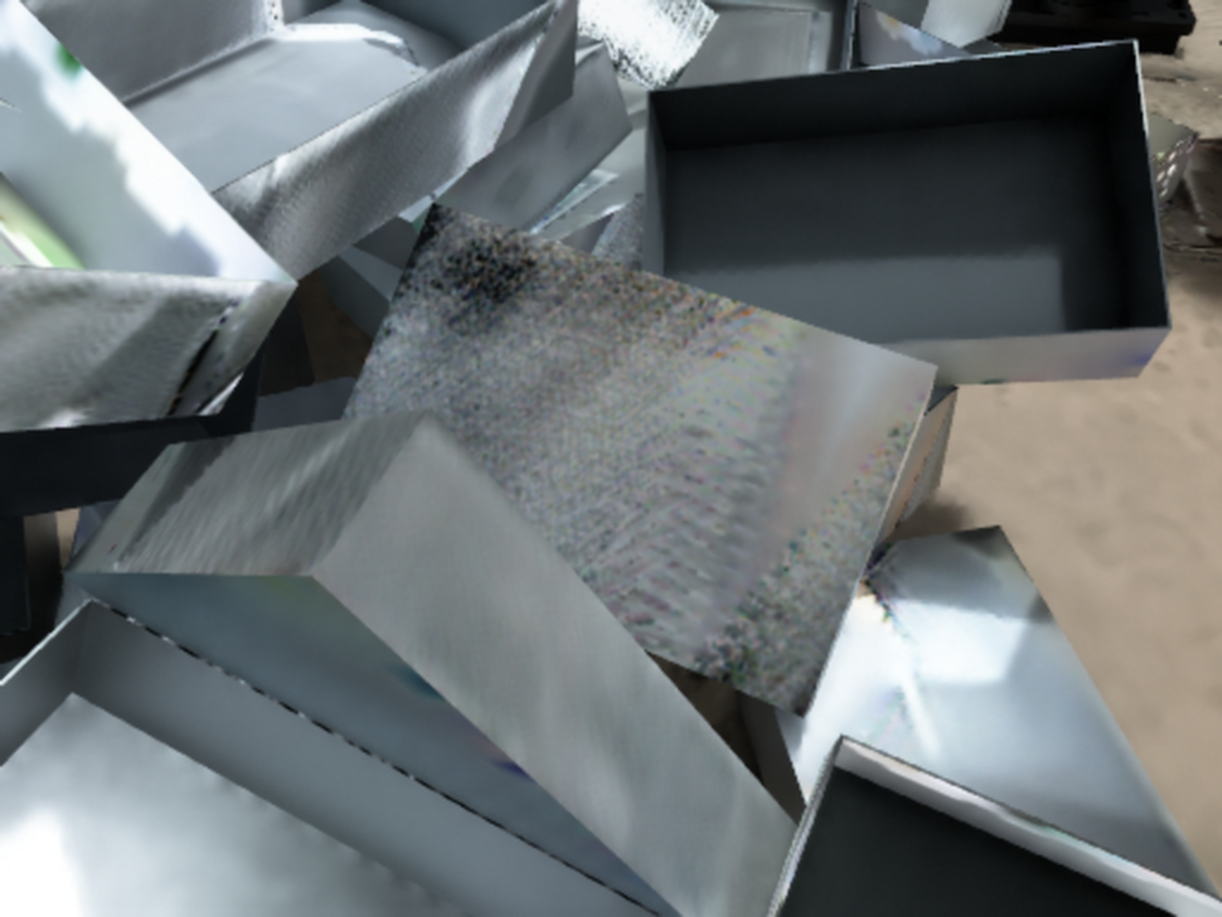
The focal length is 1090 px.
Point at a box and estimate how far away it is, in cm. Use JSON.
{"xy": [478, 648], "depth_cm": 26.2}
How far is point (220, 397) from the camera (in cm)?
32.0
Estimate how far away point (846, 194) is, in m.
0.501
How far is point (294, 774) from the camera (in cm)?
33.5
